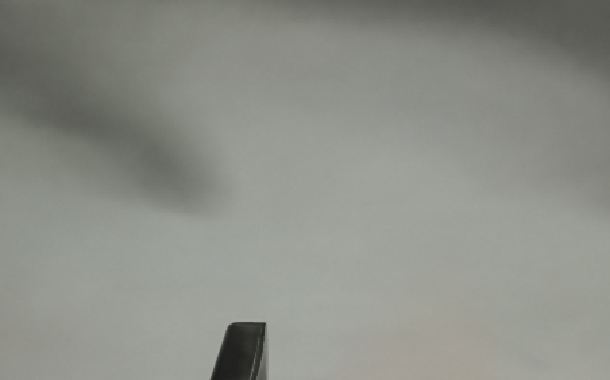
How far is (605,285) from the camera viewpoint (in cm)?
18.9

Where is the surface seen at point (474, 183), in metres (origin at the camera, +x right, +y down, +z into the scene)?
(0.032, -0.001, 0.162)

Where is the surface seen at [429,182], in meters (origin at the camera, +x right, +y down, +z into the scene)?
(0.023, -0.001, 0.163)

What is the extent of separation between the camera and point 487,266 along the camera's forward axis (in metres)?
0.18

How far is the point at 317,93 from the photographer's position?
0.475ft

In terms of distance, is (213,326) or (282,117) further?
(213,326)

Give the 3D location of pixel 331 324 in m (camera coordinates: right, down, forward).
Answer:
(0.006, 0.033, 0.210)

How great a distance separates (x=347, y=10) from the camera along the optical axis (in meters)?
0.13

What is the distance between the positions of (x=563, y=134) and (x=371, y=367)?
3.95 inches

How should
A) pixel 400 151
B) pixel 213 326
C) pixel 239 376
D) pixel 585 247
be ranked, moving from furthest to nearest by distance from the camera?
pixel 213 326
pixel 585 247
pixel 400 151
pixel 239 376

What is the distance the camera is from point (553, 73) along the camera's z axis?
0.14m

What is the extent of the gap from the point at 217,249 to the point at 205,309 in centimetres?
2.7

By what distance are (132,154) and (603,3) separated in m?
0.09

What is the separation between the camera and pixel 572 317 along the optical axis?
0.662ft

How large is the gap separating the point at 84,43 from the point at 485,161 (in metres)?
0.07

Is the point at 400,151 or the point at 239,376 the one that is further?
the point at 400,151

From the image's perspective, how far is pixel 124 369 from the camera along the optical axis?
0.24 metres

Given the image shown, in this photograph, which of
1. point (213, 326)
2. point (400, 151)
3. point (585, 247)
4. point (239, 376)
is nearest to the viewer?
point (239, 376)

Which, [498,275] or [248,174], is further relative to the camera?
[498,275]

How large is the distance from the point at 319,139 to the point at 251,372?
43 mm

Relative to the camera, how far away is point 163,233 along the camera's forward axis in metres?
0.18

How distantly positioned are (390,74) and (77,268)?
0.09m

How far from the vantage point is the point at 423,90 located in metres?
0.14
